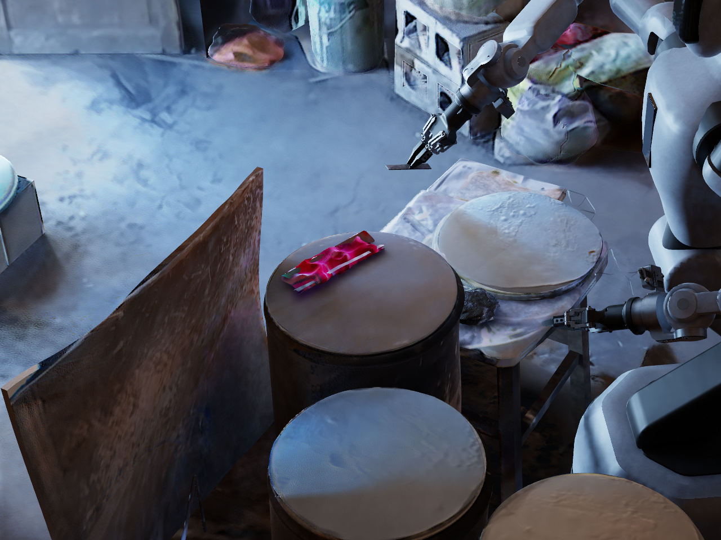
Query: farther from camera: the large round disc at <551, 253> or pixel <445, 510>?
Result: The large round disc at <551, 253>
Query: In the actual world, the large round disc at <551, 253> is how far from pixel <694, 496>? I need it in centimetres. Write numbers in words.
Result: Sixty-three centimetres
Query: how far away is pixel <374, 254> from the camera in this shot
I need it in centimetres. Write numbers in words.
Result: Three hundred sixteen centimetres
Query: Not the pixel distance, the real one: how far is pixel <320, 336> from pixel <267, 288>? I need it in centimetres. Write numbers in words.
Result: Nineteen centimetres
